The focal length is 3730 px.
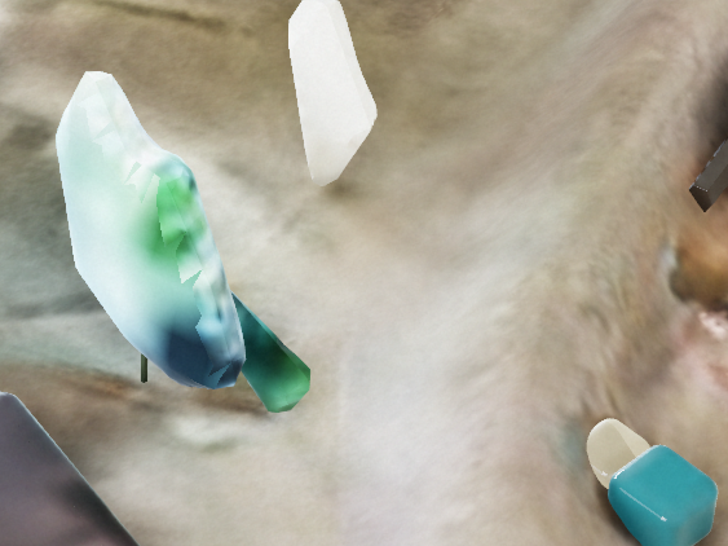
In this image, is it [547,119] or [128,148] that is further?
[547,119]

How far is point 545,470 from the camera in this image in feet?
2.150

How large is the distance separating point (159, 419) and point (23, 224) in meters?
0.059

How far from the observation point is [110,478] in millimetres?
670

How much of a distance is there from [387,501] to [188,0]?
0.151 metres

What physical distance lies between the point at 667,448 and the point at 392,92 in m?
0.122

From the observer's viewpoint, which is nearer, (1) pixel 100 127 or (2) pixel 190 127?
(1) pixel 100 127

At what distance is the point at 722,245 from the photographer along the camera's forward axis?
2.367ft

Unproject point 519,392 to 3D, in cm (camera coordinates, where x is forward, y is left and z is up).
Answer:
(66.7, -2.8, -2.1)

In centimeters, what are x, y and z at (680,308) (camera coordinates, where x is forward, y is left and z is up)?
(70.5, -6.0, -0.7)

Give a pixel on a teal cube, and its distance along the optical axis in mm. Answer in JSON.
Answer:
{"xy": [666, 491], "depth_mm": 657}

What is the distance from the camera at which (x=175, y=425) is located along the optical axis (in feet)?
2.233

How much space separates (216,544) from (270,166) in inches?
4.06

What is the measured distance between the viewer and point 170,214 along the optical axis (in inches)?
25.69

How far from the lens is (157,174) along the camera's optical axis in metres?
0.654

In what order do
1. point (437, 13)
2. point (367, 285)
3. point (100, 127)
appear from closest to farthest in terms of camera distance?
point (100, 127) → point (367, 285) → point (437, 13)

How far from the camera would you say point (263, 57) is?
0.760 m

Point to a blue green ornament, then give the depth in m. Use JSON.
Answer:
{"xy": [145, 290], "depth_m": 0.660}

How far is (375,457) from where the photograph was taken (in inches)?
26.58
